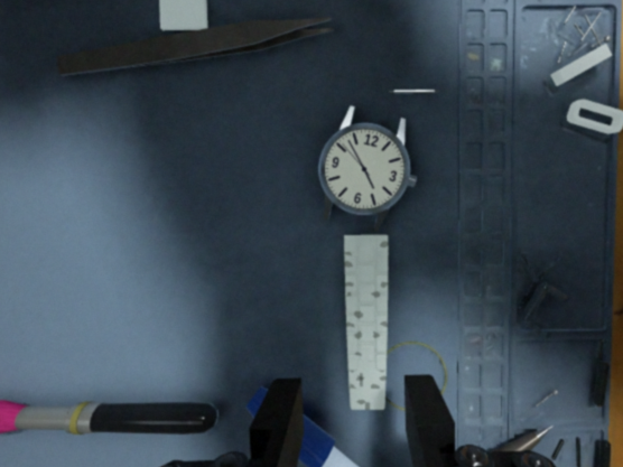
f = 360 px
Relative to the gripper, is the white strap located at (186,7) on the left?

Yes.

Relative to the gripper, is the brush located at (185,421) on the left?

Yes.

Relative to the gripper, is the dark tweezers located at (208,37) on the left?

Yes.

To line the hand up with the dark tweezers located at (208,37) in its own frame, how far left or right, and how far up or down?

Left: 0.055 m, up: 0.113 m.

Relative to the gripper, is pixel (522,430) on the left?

No.

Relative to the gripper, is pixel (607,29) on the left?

No.

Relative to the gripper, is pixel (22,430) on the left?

Yes.

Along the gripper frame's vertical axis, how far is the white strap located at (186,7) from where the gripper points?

Up: 0.126 m.

